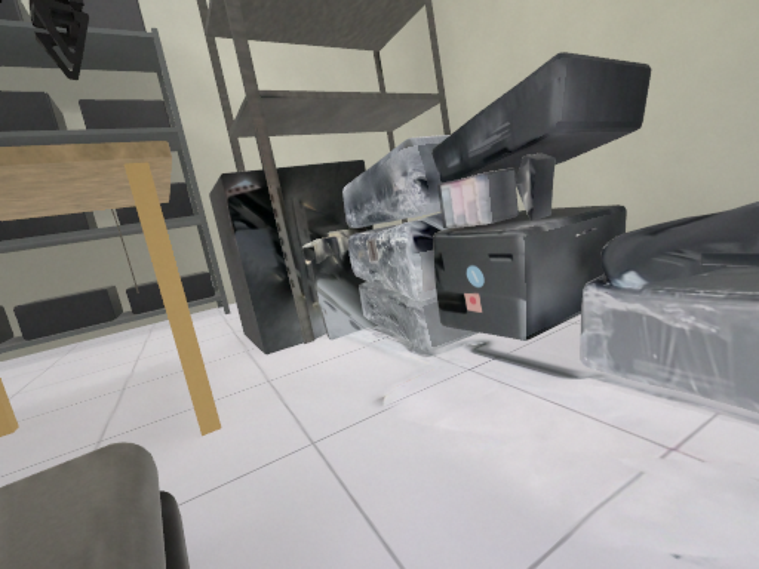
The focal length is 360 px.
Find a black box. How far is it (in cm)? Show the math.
Location: (488, 240)
Edge pixels: (520, 339), (536, 154)
Apparent span = √((536 − 520)² + (339 − 154)²) = 186 px
Physical span ≈ 34.3 cm
Depth = focal length × physical span / apparent span = 360 × 34.3 / 186 = 66.4 cm
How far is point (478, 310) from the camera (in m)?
0.790
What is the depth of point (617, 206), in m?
0.801
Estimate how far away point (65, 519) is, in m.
0.282
